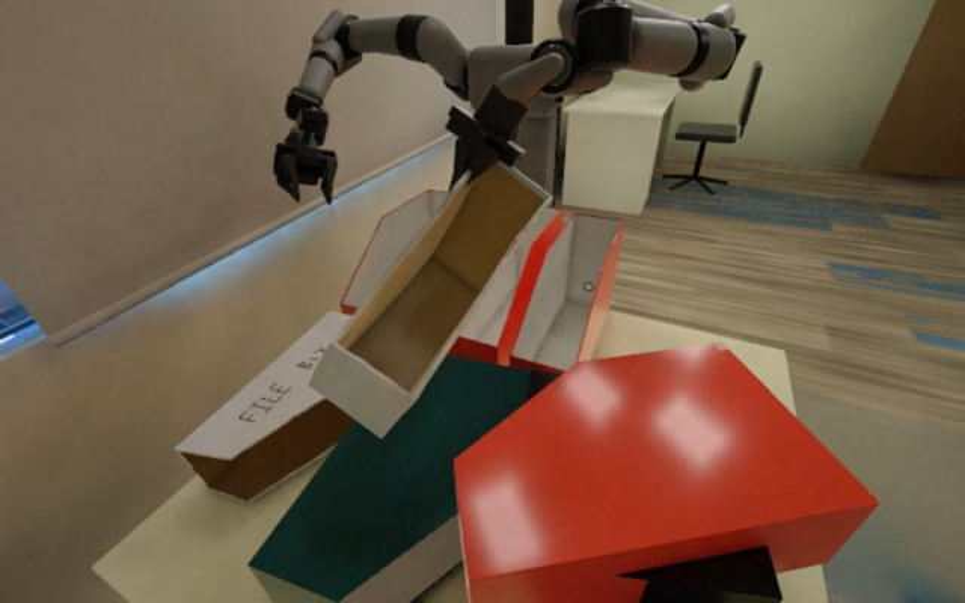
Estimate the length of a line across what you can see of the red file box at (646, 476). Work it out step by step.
True size ≈ 39.4 cm
Edges: (457, 503), (829, 450)
Apparent size = sqrt((829 - 457)^2 + (503 - 450)^2) = 376 px
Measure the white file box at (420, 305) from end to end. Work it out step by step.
True size ≈ 40.8 cm
Edges: (344, 411), (518, 172)
Apparent size = sqrt((518 - 344)^2 + (411 - 172)^2) = 296 px
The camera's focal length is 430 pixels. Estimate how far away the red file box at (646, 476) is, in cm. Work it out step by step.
Depth = focal length * true size / apparent size = 430 * 39.4 / 376 = 45.1 cm
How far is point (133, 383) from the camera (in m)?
1.029
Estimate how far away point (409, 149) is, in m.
1.844
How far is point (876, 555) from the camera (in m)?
1.284
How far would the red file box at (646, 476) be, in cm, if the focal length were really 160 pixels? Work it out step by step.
Depth = focal length * true size / apparent size = 160 * 39.4 / 376 = 16.8 cm
